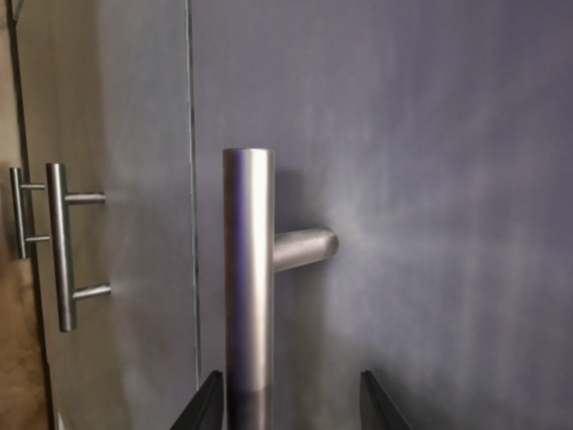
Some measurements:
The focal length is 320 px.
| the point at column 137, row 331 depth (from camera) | 9 inches |
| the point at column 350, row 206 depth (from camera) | 4 inches |
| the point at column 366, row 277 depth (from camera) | 3 inches |
